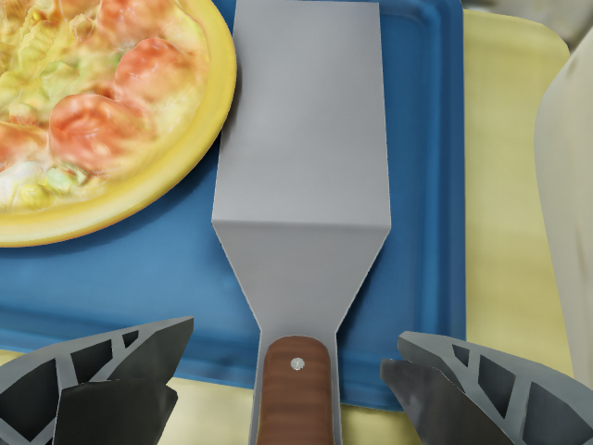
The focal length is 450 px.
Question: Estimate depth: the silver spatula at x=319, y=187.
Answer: Around 19.6 centimetres.

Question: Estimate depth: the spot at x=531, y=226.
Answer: Around 19.4 centimetres.

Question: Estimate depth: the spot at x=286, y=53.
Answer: Around 22.6 centimetres.

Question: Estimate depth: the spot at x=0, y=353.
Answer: Around 17.0 centimetres.

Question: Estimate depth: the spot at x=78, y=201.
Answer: Around 17.9 centimetres.

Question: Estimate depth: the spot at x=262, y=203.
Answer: Around 19.3 centimetres.

